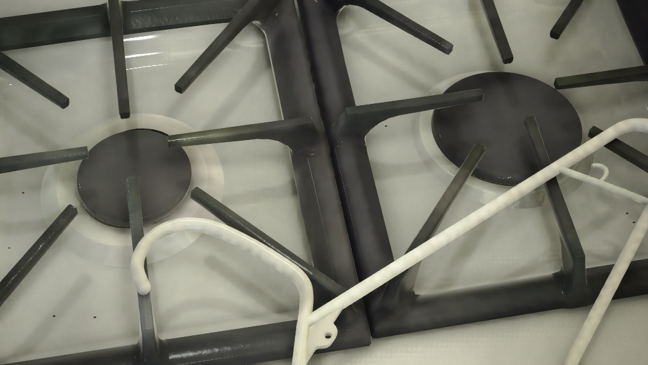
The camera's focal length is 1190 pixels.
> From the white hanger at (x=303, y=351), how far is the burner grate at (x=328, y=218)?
4.0 in
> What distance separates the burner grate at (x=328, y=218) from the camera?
26.0 in
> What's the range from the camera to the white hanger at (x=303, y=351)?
22.9 in
